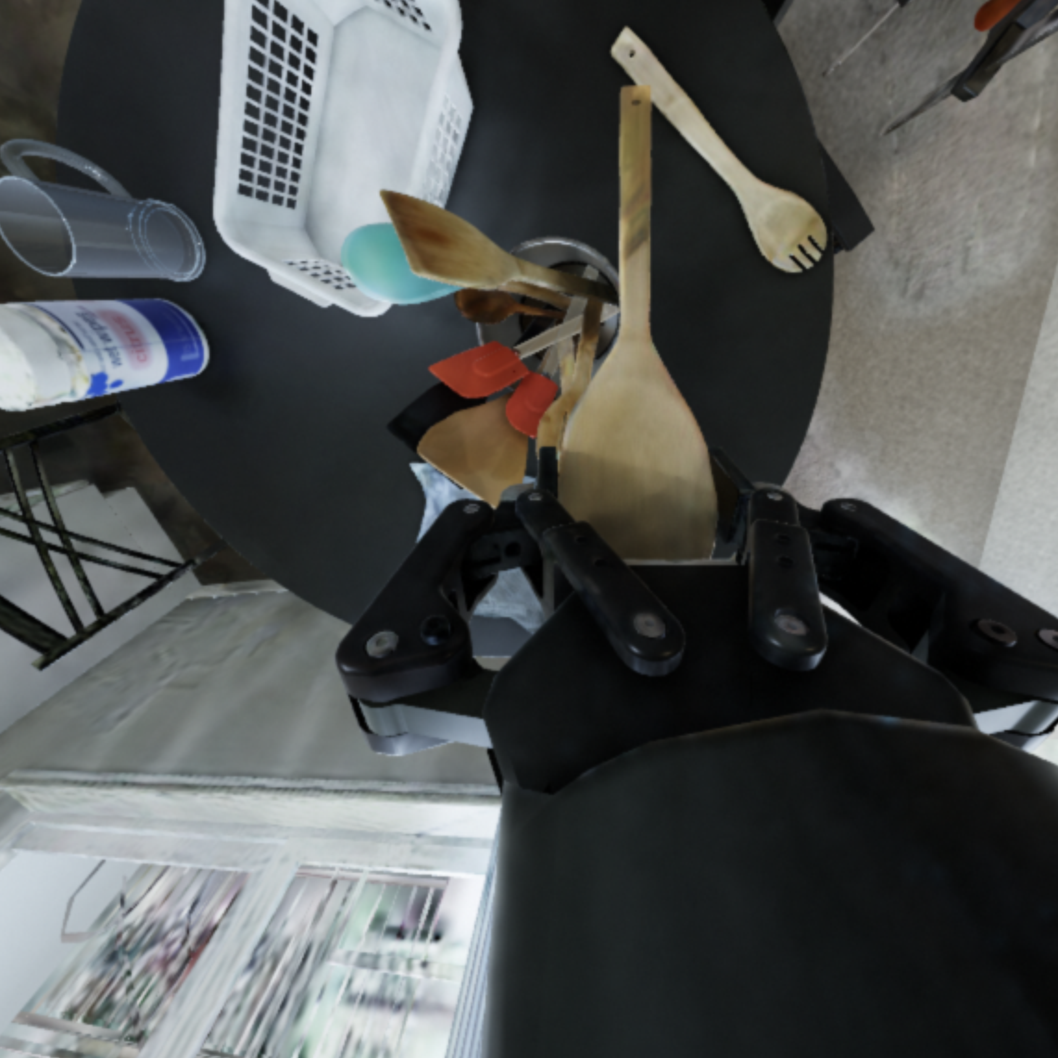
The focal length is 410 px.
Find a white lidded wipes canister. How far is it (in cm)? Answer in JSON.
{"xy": [165, 336], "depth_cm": 54.7}
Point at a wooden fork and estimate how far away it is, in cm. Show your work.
Location: (773, 238)
Edge pixels: (617, 61), (816, 261)
Span in the image = √((816 - 617)² + (261 - 61)²) = 282 px
True span ≈ 29.1 cm
Depth = focal length × true span / span in the image = 410 × 29.1 / 282 = 42.3 cm
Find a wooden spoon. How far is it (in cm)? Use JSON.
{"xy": [612, 464], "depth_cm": 16.1}
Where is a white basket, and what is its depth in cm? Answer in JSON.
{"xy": [393, 128], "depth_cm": 46.0}
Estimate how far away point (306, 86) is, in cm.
45.7
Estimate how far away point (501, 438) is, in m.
0.368
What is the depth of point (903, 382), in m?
1.176
